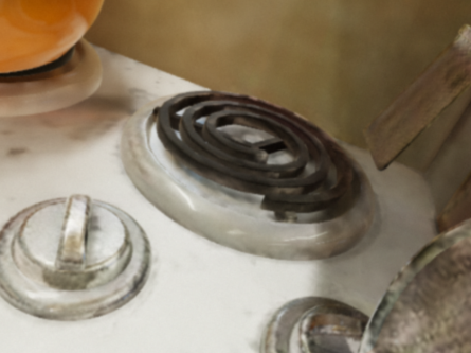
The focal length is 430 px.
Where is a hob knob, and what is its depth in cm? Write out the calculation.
Location: (46, 251)
Endpoints: (19, 269), (123, 222)
Size in pixels = √((123 − 19)² + (269 − 222)²) = 114 px
Real size ≈ 3.5 cm
Distance from the camera = focal length × real size ÷ size in pixels = 430 × 3.5 ÷ 114 = 13.2 cm
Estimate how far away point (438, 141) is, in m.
0.274
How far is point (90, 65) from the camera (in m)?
0.248
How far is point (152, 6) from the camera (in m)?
0.283
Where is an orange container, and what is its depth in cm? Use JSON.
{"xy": [23, 0], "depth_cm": 16.6}
